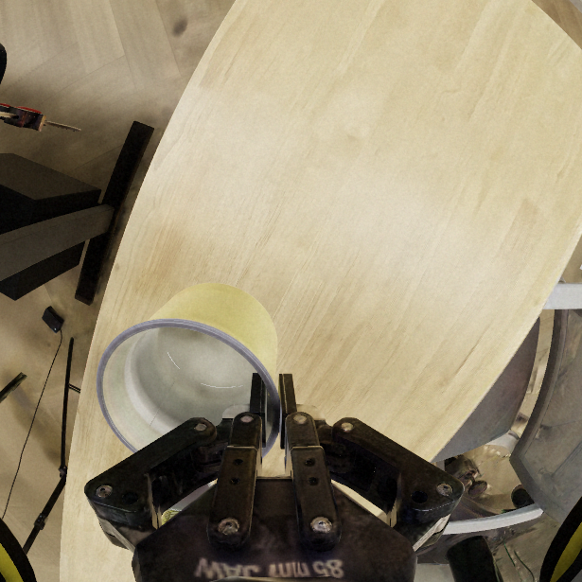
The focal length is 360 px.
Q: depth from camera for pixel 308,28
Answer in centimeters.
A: ~30.1 cm.
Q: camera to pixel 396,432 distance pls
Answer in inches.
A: ~17.8 in.
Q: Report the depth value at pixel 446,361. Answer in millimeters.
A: ~421 mm.
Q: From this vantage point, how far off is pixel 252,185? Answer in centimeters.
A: ~35.0 cm.
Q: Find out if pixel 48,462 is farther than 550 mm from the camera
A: Yes.
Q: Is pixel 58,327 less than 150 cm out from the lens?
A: Yes.
